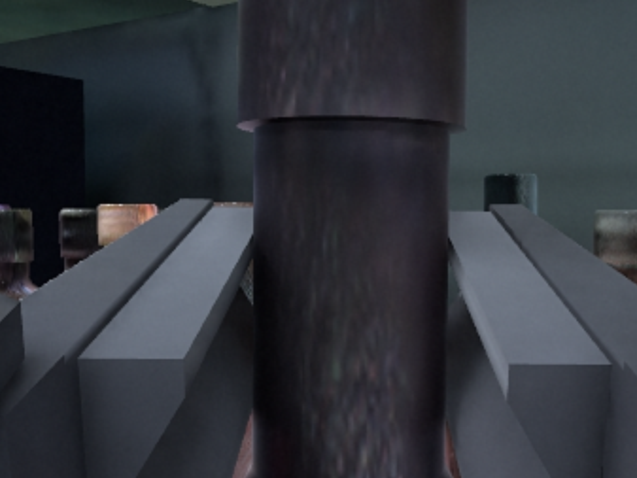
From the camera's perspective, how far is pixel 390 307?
8.8 cm

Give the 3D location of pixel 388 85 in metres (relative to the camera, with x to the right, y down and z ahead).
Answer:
(0.007, -0.016, 0.085)

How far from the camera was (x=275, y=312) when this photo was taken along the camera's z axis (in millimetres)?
91

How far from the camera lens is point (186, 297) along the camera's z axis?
0.072 m

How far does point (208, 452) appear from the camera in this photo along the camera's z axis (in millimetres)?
77

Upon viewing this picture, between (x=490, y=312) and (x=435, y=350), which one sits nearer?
(x=490, y=312)

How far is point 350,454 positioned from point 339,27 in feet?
0.151

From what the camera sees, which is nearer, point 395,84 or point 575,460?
point 575,460

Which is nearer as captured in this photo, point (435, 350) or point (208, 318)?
point (208, 318)

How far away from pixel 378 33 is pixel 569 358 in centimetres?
4.2

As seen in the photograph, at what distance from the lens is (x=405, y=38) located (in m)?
0.085

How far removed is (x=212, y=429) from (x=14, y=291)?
338mm

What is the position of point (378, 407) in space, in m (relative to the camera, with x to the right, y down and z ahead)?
(0.007, 0.018, 0.088)

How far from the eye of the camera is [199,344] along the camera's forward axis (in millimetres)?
64

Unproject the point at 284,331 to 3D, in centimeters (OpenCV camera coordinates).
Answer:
(-0.4, 1.0, 9.0)

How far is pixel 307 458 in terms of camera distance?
0.089 m

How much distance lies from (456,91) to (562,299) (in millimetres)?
30

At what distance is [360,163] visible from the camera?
86 mm

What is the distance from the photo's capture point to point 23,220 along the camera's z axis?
39.7 centimetres
